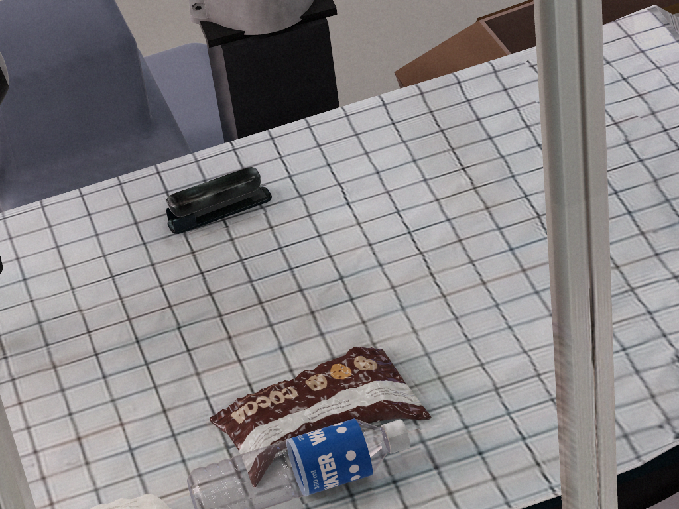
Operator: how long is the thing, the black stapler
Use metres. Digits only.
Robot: 0.12
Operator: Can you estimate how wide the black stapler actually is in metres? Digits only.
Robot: 0.05
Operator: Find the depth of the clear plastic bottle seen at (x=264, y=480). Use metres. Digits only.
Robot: 2.24
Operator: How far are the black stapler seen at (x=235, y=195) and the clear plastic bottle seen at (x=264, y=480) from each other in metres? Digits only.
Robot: 0.46
